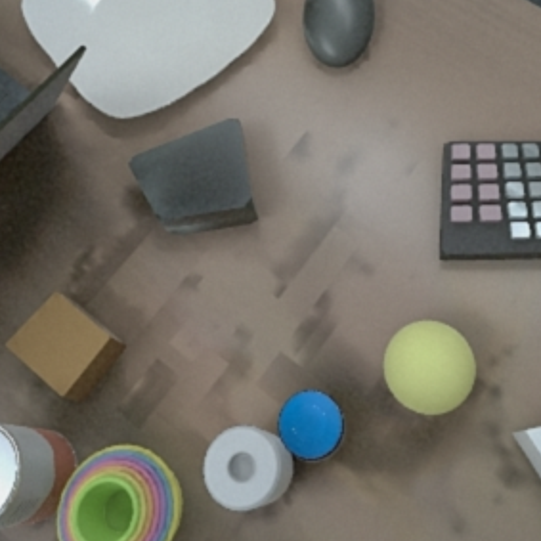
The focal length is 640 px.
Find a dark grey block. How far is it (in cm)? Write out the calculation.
Location: (213, 159)
Endpoints: (151, 205), (250, 166)
Size in the image = sqrt((250 - 151)^2 + (205 - 166)^2) = 106 px
True size: about 8.7 cm
Depth = focal length * true size / size in the image = 640 * 8.7 / 106 = 52.5 cm
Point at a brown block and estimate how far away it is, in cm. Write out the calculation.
Location: (60, 331)
Endpoints: (32, 316), (102, 378)
Size in the image = sqrt((102 - 32)^2 + (378 - 316)^2) = 94 px
True size: about 7.3 cm
Depth = focal length * true size / size in the image = 640 * 7.3 / 94 = 49.7 cm
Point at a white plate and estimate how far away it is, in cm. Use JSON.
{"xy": [167, 10], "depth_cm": 65.7}
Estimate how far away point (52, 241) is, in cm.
56.6
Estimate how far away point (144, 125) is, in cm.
60.9
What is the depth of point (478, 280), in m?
0.529
